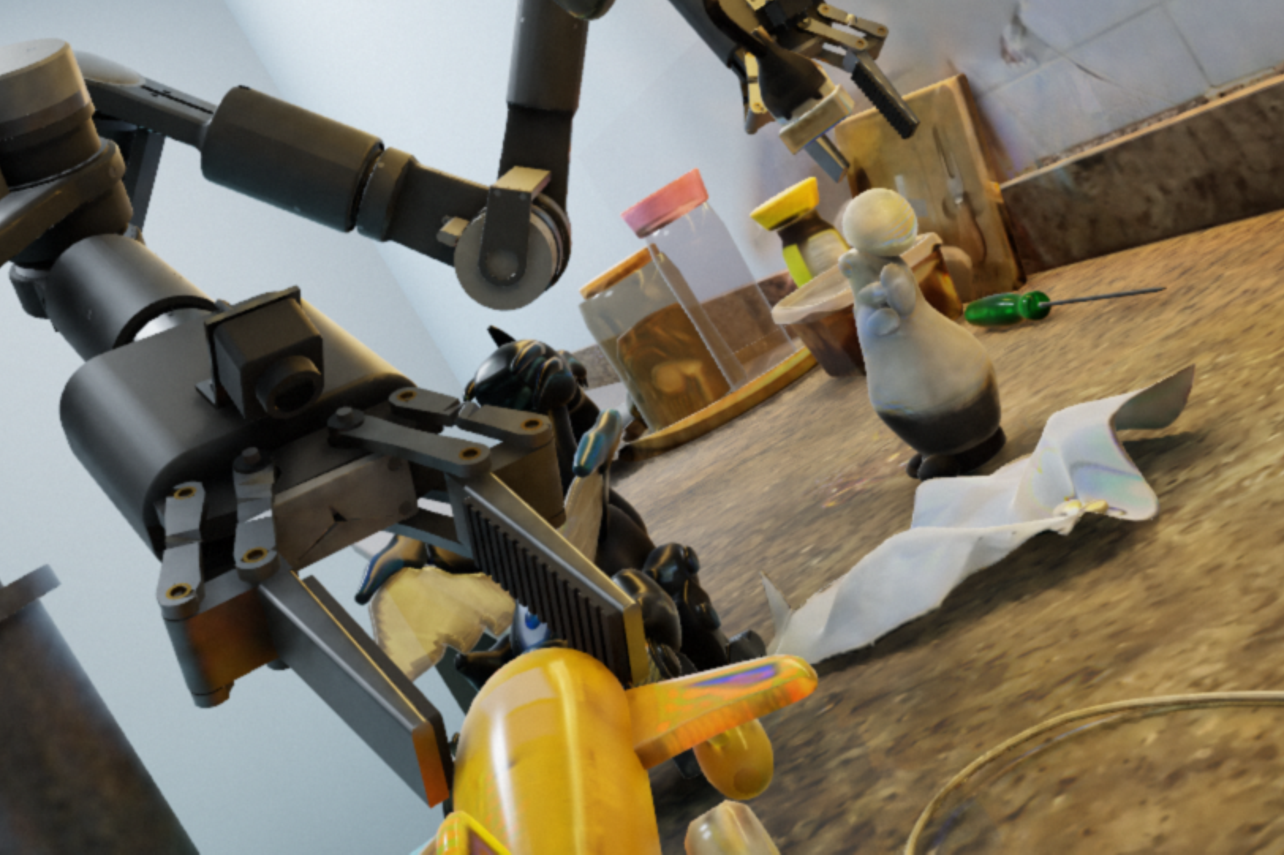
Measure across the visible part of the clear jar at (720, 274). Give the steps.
Physical size: about 7.2 cm
Edges: (678, 301), (744, 260)
Size in pixels = sqrt((744 - 678)^2 + (301 - 260)^2) = 78 px
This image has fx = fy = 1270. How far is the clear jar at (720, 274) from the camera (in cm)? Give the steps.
Depth = focal length * physical size / size in pixels = 1270 * 7.2 / 78 = 117.2 cm
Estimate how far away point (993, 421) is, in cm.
63.2
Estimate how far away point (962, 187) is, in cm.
100.4
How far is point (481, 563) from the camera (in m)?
0.324
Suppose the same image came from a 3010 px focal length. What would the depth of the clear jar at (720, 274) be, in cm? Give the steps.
Depth = focal length * physical size / size in pixels = 3010 * 7.2 / 78 = 277.8 cm
